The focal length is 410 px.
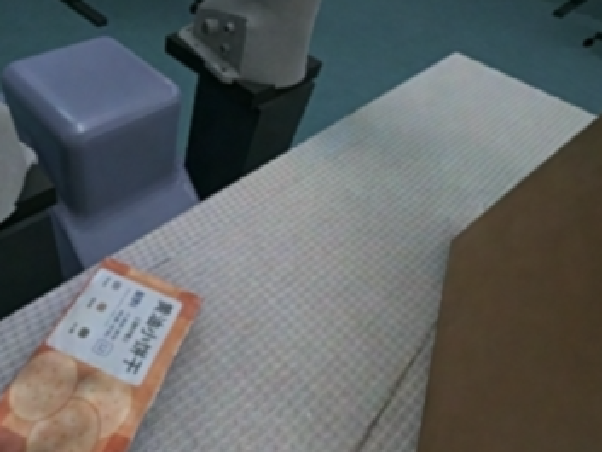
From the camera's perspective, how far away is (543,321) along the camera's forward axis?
14.30 inches

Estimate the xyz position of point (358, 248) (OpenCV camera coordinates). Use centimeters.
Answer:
(5.1, 2.6, 50.7)

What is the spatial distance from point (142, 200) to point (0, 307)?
0.930ft

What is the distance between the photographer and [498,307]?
0.412 metres

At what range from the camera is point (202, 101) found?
0.696 metres

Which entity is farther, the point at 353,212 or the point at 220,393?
the point at 353,212

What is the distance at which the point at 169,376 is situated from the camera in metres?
0.332

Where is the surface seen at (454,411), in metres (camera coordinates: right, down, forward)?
(0.106, 0.146, 0.375)

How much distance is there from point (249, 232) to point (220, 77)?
0.933 feet

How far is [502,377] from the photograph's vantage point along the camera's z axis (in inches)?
14.16

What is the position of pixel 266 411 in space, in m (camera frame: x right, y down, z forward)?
(-0.034, 0.155, 0.347)

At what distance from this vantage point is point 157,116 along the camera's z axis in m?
0.545

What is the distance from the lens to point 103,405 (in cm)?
25.5

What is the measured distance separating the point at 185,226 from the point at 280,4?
0.335m

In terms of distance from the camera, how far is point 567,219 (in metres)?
0.410

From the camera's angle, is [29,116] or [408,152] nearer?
[29,116]

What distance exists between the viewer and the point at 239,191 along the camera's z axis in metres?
0.503

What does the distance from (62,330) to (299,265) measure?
25.7cm

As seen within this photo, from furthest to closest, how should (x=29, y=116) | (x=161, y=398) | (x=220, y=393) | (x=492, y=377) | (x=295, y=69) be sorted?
(x=295, y=69)
(x=29, y=116)
(x=492, y=377)
(x=220, y=393)
(x=161, y=398)

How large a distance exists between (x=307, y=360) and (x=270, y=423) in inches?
2.74

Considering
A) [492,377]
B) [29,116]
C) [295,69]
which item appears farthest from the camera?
[295,69]

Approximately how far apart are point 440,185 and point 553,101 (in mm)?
388
